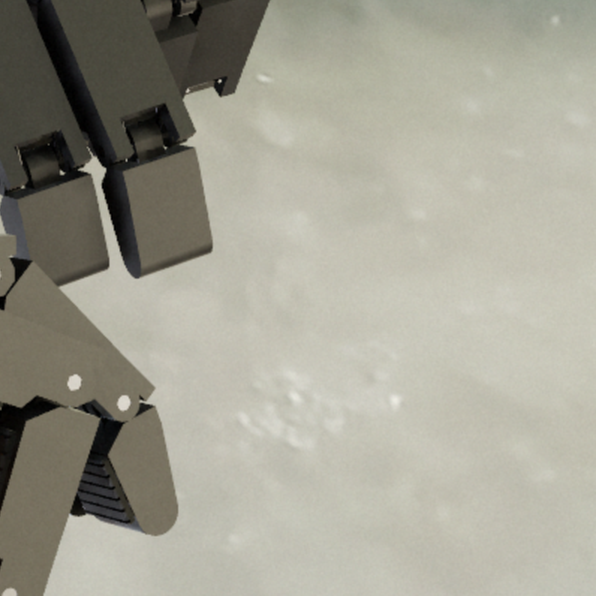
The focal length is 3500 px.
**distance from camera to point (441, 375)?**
Roughly 2.44m

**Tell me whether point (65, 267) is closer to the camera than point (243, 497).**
Yes

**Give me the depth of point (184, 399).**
Roughly 2.40m

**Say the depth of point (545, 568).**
Roughly 2.30m

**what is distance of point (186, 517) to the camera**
Roughly 2.31m

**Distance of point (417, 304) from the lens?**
Roughly 2.49m

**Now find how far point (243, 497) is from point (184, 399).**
Roughly 0.10m

